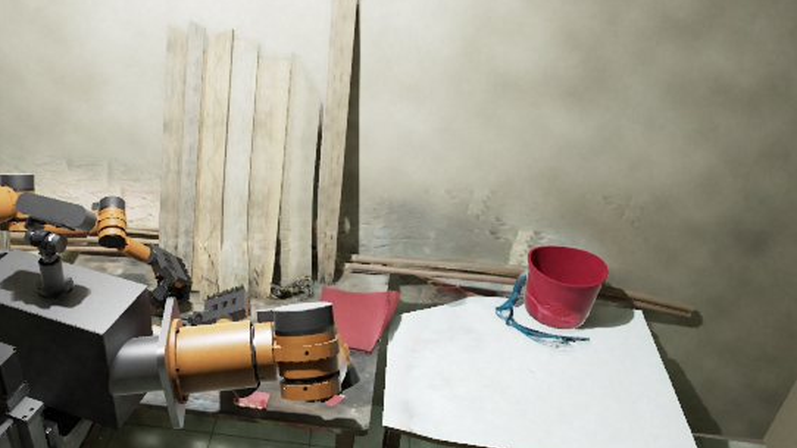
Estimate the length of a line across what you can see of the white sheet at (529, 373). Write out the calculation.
Actual span ≈ 87.8 cm
Opposite edges: (388, 351), (676, 396)
Span in the image = √((676 - 388)² + (396 - 351)²) = 291 px
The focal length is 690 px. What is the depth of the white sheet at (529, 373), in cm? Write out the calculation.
Distance from the camera = focal length · actual span / span in the image = 690 · 87.8 / 291 = 208.2 cm
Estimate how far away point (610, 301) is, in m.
2.532
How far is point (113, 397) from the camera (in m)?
1.380
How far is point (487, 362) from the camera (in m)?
2.207
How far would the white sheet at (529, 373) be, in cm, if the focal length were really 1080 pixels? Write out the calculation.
Distance from the camera = focal length · actual span / span in the image = 1080 · 87.8 / 291 = 325.9 cm
